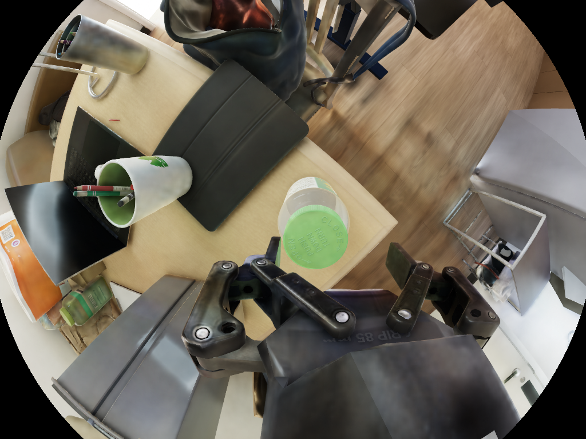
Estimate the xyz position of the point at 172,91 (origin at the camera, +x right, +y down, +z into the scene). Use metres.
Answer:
(-0.222, -0.236, 0.291)

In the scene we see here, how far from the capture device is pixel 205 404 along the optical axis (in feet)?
0.603

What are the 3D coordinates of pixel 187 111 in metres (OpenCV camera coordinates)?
(-0.180, -0.185, 0.292)

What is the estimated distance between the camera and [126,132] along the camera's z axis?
1.035 feet

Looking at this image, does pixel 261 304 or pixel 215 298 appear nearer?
pixel 215 298

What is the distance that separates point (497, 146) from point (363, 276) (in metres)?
1.263

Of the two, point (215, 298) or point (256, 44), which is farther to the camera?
point (256, 44)

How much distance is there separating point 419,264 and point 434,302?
30mm

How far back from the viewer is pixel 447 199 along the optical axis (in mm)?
1080

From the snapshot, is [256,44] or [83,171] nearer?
[256,44]

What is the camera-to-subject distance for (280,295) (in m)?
0.089

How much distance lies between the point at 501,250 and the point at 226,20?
5.450ft

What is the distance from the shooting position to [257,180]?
326 millimetres

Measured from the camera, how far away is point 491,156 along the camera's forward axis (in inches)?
32.74

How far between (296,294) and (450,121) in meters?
1.421

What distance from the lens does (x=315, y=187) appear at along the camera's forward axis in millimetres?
226

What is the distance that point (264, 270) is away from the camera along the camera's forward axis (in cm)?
10.4
